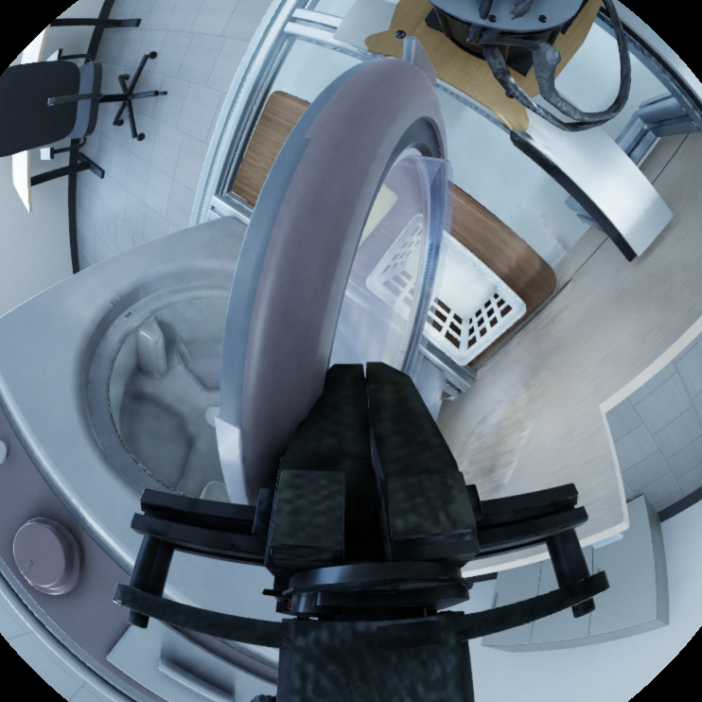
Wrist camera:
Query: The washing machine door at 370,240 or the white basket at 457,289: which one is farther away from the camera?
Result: The white basket.
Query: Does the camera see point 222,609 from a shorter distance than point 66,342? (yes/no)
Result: Yes.
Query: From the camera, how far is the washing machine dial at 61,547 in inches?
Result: Approx. 3.6 inches.
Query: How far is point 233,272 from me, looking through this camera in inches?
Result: Approx. 12.7 inches.
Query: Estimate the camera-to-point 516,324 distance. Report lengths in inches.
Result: Approx. 13.6 inches.
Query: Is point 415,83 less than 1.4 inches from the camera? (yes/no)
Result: No.
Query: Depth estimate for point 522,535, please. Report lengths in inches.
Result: Approx. 1.8 inches.
